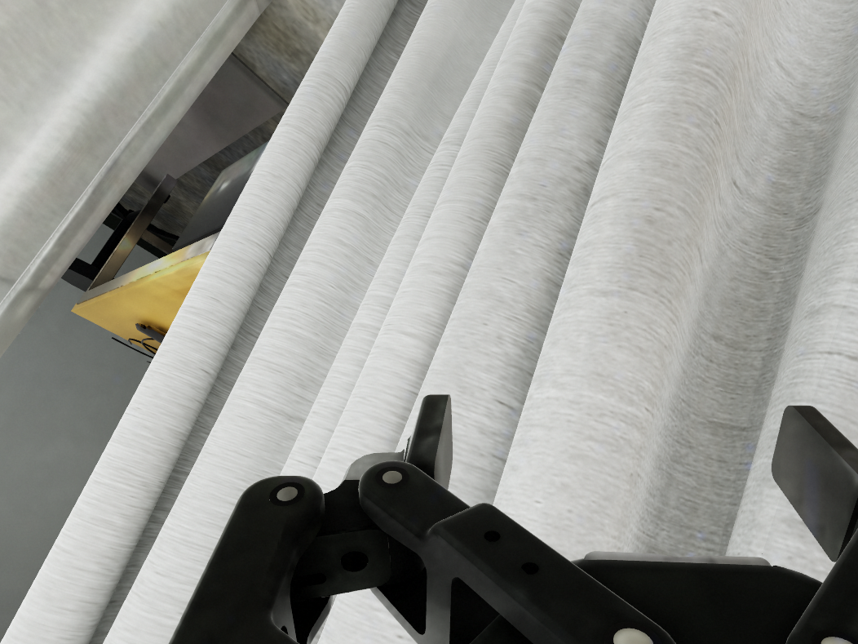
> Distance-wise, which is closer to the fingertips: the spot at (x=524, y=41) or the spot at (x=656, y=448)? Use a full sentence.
Considering the spot at (x=524, y=41) and the spot at (x=656, y=448), the one nearest the gripper tips turns out to be the spot at (x=656, y=448).
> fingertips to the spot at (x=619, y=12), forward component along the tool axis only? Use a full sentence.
The approach-axis offset between the TCP and the spot at (x=619, y=12) is 28.6 cm.
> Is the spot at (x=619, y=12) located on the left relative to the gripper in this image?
No.
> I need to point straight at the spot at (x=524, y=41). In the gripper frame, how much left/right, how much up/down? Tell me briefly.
Shift 1.9 cm to the left and 11.9 cm up.
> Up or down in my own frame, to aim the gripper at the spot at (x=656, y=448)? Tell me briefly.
It's down in the gripper's frame.
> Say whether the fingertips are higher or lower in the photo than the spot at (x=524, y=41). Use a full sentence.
The fingertips are lower in the photo.
